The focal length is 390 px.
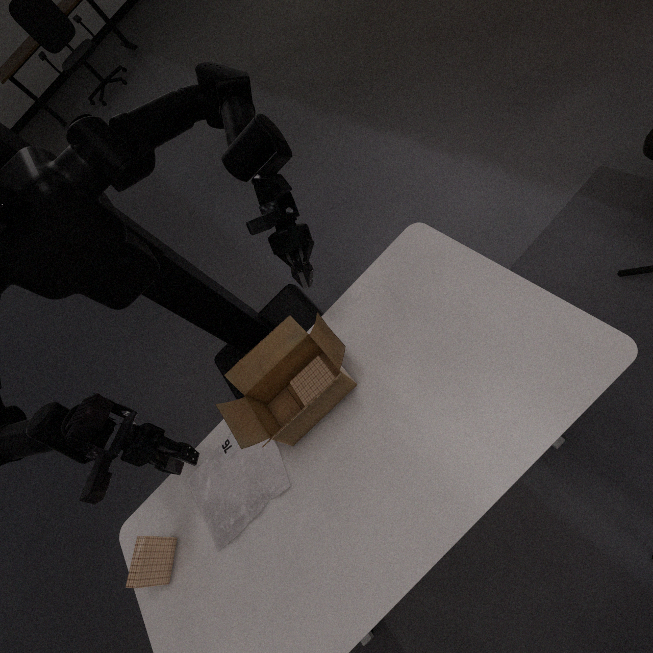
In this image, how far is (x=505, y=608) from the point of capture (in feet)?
4.190

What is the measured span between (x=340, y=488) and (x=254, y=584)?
0.285 metres

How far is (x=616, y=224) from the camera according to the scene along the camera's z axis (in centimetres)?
161.5

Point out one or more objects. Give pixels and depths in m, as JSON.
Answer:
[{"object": "clear bubble wrap", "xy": [220, 495], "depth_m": 0.996}, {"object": "brown cardboard box", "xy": [283, 361], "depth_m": 0.969}, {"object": "bigger plaid box", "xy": [154, 570], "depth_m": 0.930}]

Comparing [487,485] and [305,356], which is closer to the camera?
[487,485]

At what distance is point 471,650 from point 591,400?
1057mm

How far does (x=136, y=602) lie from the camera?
6.226 feet

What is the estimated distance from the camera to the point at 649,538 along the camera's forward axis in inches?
46.99

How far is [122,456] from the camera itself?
0.774 meters

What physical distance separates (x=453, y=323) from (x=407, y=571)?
52.0cm

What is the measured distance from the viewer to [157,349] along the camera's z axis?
2.609 m

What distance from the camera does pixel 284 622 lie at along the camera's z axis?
2.662 feet

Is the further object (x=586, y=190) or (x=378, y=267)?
(x=586, y=190)

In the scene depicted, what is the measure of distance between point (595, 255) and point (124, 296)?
5.681 feet

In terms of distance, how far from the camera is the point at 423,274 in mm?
1000

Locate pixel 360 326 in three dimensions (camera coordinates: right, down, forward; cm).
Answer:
(8.9, 0.1, 102.0)

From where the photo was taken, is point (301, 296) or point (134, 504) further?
point (134, 504)

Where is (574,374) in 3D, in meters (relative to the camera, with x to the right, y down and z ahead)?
(0.479, 0.093, 0.762)
